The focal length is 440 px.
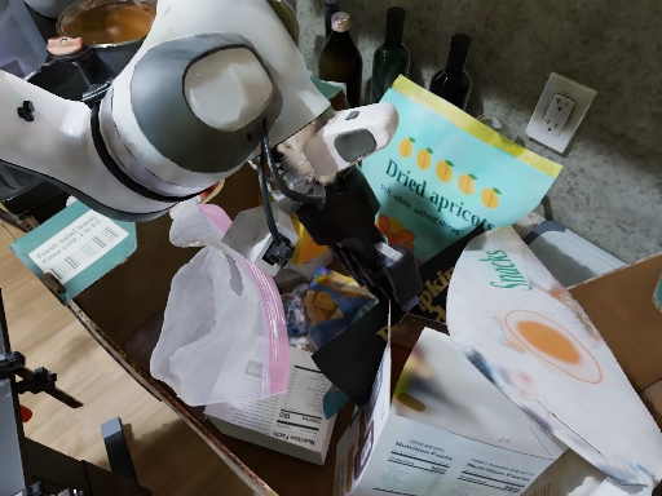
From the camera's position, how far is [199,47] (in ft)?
0.905

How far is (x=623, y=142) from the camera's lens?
25.22 inches

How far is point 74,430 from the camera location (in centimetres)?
143.3

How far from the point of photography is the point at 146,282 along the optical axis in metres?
0.611

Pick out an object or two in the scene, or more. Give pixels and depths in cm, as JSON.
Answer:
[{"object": "plastic zip bag", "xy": [224, 333], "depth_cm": 45.7}]

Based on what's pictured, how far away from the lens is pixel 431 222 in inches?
21.82

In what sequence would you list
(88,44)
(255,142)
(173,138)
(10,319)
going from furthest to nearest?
1. (10,319)
2. (88,44)
3. (255,142)
4. (173,138)

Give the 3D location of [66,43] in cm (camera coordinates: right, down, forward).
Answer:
(-48.2, -37.3, 80.5)

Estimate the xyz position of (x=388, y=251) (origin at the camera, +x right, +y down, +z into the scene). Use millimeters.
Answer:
(50, 3, 385)

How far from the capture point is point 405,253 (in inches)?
14.79

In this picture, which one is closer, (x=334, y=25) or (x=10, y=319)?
(x=334, y=25)

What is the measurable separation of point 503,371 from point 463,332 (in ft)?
0.118

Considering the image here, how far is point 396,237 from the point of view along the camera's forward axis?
59.2 cm

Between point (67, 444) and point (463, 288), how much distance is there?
5.013ft

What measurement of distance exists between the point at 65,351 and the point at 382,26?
4.995 feet

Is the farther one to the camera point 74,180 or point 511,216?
point 511,216

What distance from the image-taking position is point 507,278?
408mm

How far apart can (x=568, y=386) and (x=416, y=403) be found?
106 millimetres
